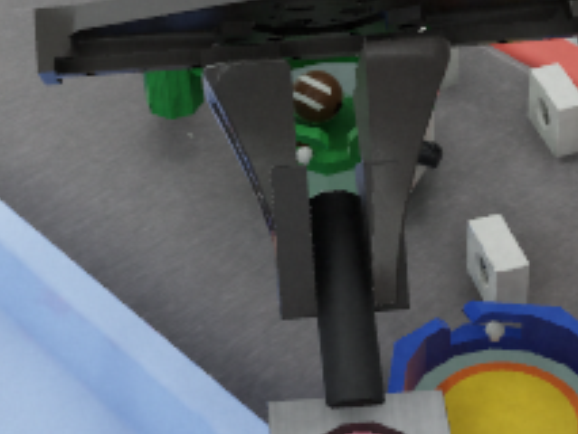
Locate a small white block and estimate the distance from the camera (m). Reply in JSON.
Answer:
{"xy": [546, 88], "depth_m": 0.676}

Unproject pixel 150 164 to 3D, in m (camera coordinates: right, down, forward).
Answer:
(-0.060, -0.023, 0.693)

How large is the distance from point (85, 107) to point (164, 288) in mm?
128

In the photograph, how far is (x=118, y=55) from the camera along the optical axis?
0.46 m

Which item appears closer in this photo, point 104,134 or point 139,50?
point 139,50

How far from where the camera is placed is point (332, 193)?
1.501 feet

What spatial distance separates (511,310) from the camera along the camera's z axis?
1.779 ft

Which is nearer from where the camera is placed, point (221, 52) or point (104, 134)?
point (221, 52)

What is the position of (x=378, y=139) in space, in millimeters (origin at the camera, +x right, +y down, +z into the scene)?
(25, -21, 442)

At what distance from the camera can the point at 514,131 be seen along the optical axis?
697mm

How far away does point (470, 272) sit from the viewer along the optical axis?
0.63 m

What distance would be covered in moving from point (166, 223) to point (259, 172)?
0.743 feet

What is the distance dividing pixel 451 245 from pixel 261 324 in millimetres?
86

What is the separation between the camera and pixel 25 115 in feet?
2.37

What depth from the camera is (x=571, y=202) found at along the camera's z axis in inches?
26.03

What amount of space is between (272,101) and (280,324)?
0.19m

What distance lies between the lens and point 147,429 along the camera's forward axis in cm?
56.9
